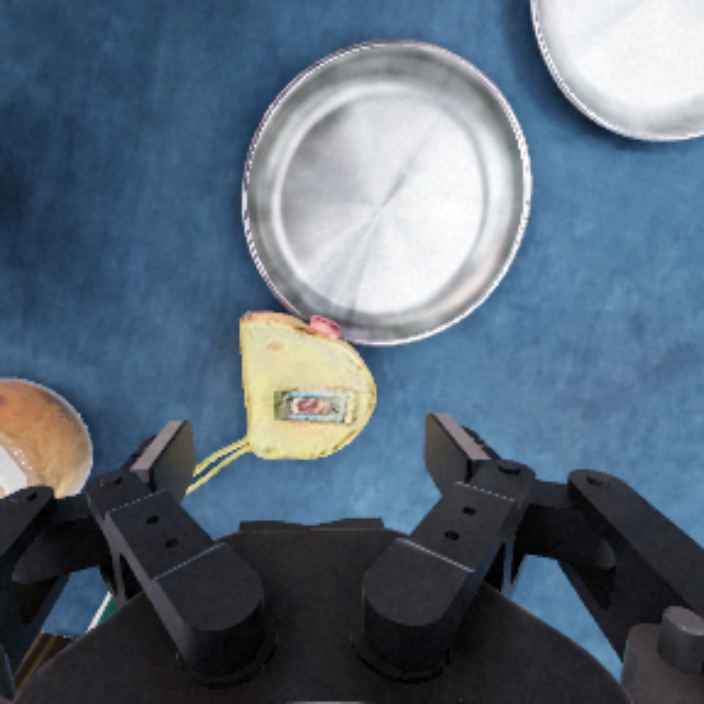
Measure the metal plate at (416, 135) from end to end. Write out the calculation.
Real span: about 13.9 cm
Opposite edges: (386, 39), (386, 344)
Span in the image = 344 - 39 = 305 px
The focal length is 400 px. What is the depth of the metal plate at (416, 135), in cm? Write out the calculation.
Distance = focal length * real span / span in the image = 400 * 13.9 / 305 = 18.2 cm
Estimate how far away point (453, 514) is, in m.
0.08
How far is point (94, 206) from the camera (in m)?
0.21
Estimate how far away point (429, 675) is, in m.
0.05
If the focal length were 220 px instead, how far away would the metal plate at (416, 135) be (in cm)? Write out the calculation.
Distance = focal length * real span / span in the image = 220 * 13.9 / 305 = 10.0 cm
